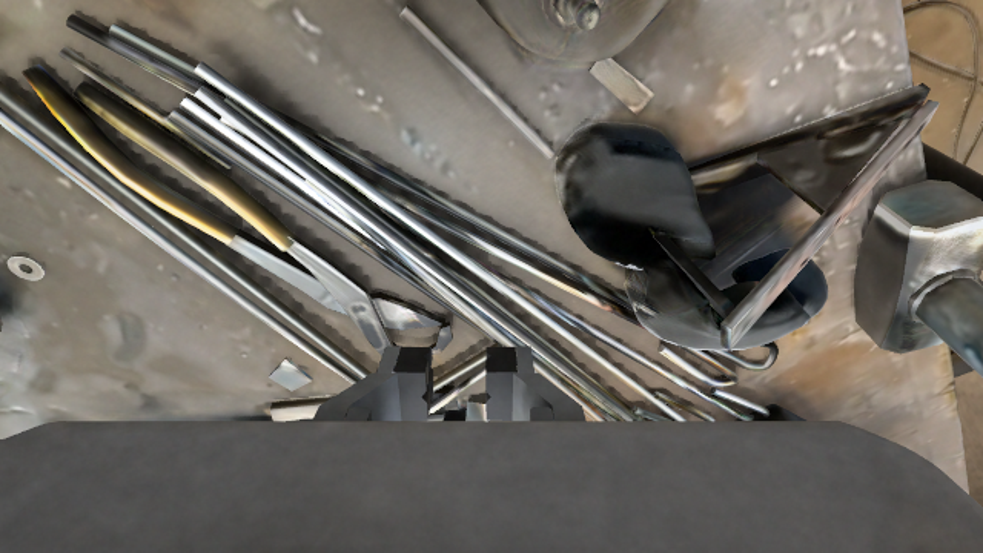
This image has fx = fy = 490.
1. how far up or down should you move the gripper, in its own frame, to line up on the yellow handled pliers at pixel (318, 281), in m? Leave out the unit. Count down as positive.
0.029
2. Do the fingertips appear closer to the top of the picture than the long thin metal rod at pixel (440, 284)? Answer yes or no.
no
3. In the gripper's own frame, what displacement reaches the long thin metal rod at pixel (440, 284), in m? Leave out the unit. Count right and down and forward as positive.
(-0.021, 0.032, 0.131)
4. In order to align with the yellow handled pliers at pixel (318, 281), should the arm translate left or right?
left
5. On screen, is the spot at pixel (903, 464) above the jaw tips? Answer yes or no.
no
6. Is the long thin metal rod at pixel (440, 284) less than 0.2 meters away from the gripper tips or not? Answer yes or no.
yes
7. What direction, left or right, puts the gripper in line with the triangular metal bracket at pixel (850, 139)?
right
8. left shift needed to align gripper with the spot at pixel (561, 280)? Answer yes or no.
no
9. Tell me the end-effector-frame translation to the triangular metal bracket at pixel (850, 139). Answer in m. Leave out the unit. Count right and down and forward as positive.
(0.194, -0.056, 0.118)
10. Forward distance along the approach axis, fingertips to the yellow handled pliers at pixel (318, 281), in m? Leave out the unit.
0.130
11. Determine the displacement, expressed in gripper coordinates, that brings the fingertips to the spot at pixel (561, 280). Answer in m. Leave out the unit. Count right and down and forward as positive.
(0.054, 0.034, 0.141)
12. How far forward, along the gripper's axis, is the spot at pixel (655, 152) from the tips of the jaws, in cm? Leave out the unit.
10.2
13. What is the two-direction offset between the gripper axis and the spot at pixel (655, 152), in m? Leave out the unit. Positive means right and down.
(0.089, -0.052)
